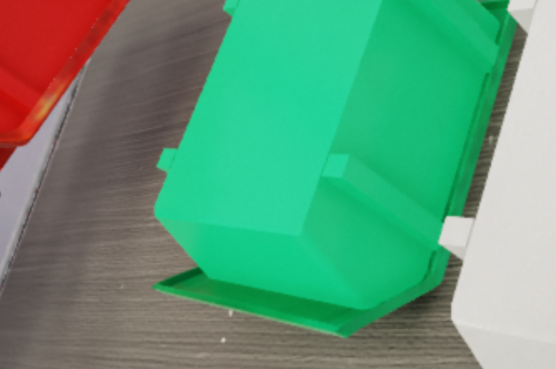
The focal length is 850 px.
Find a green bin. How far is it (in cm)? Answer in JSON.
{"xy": [372, 182], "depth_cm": 32.9}
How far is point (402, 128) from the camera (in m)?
0.357
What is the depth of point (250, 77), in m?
0.387
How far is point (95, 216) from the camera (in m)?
0.571
